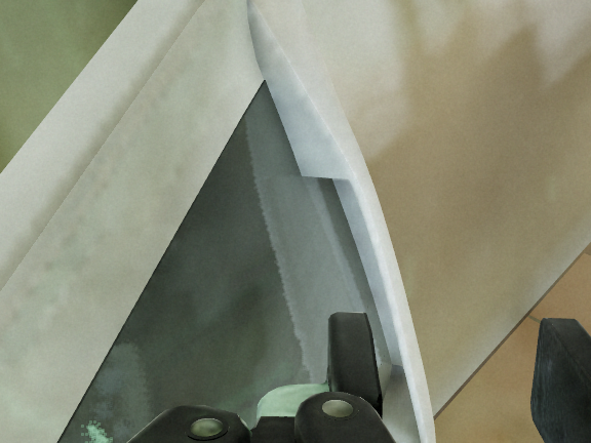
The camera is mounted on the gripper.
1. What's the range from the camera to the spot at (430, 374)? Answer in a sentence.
The spot at (430, 374) appears at a camera distance of 144.4cm.
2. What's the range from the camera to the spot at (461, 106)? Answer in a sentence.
The spot at (461, 106) appears at a camera distance of 118.7cm.
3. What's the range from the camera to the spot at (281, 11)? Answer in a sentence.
The spot at (281, 11) appears at a camera distance of 24.0cm.
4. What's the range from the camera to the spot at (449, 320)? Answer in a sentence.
The spot at (449, 320) appears at a camera distance of 141.5cm.
